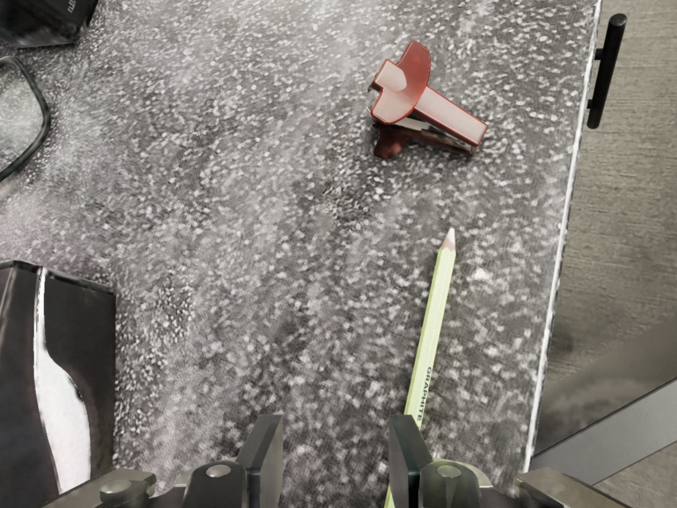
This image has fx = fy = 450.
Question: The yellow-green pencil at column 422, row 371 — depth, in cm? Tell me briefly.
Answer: Looks like 18.6 cm.

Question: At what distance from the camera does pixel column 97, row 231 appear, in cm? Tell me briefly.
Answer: 29.4 cm, roughly.

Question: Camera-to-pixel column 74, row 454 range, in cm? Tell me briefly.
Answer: 22.1 cm.

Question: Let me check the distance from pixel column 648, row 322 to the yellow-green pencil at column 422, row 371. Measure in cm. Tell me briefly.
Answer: About 91.8 cm.

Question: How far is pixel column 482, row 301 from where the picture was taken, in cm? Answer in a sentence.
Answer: Its depth is about 19.0 cm.

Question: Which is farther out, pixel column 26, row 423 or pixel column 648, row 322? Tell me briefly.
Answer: pixel column 648, row 322

